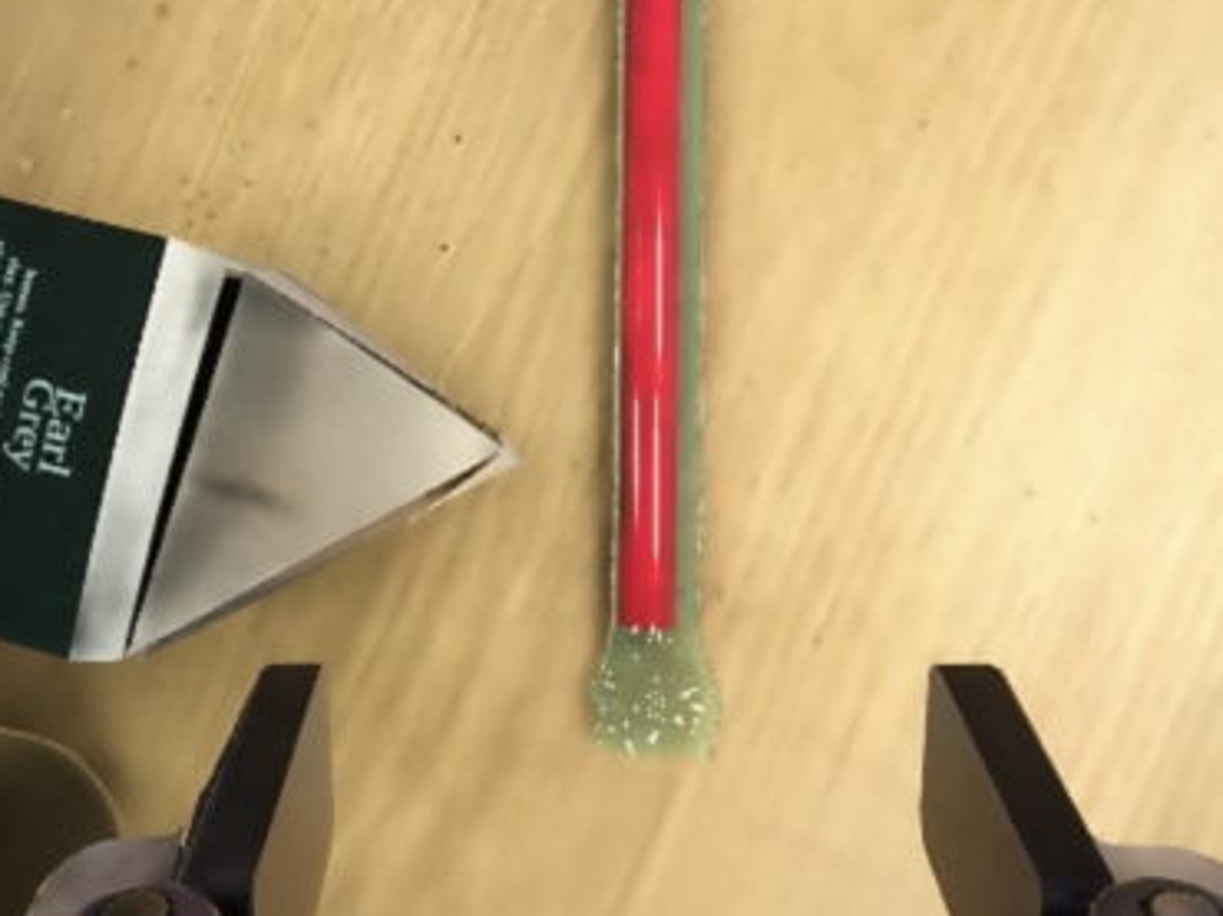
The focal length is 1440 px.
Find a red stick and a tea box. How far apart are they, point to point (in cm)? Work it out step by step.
Red stick: at (656, 229), depth ~ 28.3 cm
Tea box: at (28, 471), depth ~ 23.3 cm
Gap across the image ~ 11.3 cm
Depth gap = 28.3 - 23.3 = 5.0 cm
Distance = sqrt(gap across the image**2 + depth gap**2) = sqrt(11.3**2 + 5.0**2) = 12.4 cm
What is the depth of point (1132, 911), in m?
0.11
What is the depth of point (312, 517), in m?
0.23
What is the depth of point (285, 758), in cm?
13.0
